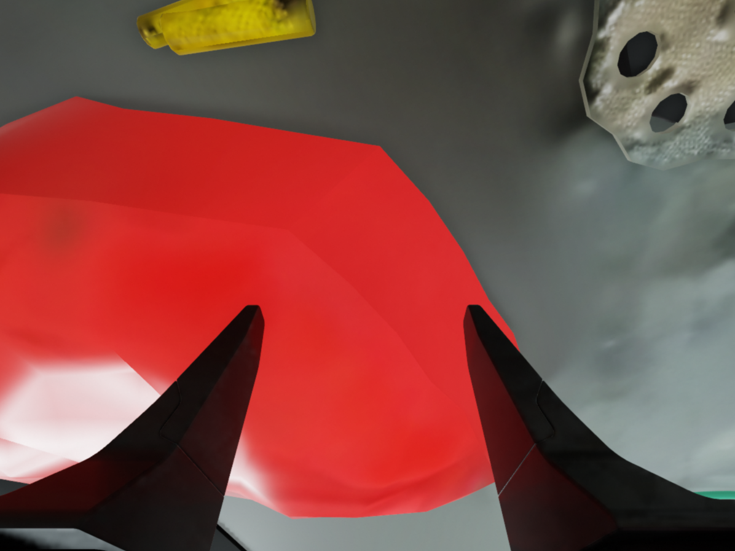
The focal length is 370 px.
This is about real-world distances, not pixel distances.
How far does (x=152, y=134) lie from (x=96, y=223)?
47 mm

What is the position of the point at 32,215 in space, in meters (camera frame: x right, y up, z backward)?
(-0.123, 0.022, -0.140)

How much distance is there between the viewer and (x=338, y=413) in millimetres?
172

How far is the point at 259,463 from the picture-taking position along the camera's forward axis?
176 millimetres

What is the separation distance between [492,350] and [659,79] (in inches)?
5.59

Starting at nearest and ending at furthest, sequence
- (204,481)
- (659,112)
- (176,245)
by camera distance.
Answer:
(204,481) → (176,245) → (659,112)

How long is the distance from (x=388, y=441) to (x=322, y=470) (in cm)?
3.5

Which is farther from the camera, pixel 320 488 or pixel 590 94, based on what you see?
pixel 320 488

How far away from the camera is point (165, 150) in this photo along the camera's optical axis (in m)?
0.157

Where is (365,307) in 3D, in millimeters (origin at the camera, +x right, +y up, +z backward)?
(-1, -13, -157)

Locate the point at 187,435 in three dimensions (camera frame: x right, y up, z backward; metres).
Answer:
(-0.042, -0.037, -0.088)

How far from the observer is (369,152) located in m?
0.166

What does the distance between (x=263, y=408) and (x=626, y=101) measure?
20.3cm

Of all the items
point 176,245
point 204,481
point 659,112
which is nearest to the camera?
point 204,481

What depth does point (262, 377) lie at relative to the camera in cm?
15.5

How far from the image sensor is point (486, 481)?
21.8 centimetres

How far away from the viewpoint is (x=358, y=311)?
157 millimetres

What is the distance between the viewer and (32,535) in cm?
6.3

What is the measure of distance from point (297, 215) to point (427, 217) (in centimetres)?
6.7

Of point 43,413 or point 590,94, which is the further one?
point 43,413

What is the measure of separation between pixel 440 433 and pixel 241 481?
0.331ft

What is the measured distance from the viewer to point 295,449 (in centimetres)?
17.4

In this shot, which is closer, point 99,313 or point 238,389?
point 238,389
